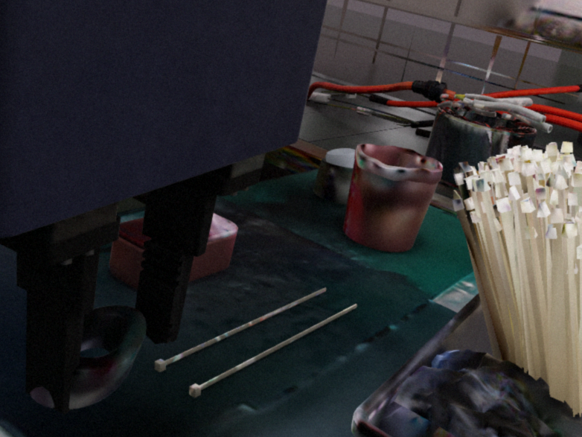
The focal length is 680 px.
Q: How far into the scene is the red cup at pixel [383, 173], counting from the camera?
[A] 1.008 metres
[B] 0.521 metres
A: [B] 0.521 metres
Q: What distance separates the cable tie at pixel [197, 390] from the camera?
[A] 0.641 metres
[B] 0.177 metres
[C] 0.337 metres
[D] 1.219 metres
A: [C] 0.337 metres
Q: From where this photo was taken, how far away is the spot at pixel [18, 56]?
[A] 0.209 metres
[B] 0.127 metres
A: [B] 0.127 metres
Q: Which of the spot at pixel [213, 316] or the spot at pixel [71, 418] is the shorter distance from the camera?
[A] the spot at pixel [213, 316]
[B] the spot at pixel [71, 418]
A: [B] the spot at pixel [71, 418]
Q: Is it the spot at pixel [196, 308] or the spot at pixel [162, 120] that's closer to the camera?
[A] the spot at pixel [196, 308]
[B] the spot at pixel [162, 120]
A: [B] the spot at pixel [162, 120]
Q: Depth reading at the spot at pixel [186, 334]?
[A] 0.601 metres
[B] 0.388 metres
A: [B] 0.388 metres
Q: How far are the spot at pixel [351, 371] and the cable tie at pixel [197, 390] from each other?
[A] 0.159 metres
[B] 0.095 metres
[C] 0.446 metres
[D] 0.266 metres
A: [B] 0.095 metres
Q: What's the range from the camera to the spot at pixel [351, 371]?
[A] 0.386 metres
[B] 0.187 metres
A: [A] 0.386 metres
